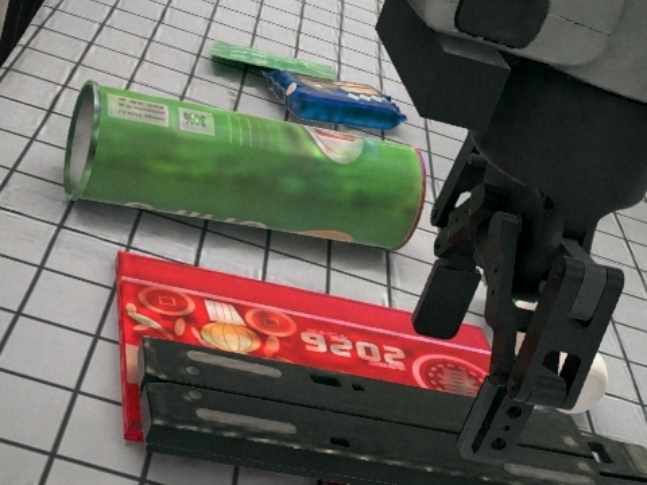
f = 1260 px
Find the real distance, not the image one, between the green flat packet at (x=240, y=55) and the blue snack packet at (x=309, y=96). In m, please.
I get 0.076 m.
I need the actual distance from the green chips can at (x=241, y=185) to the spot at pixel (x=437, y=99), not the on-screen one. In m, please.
That's roughly 0.275 m.
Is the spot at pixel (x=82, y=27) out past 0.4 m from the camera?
Yes.
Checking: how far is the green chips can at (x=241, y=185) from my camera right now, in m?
About 0.700 m from the camera.
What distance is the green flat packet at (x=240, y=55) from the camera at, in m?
Roughly 0.954 m.
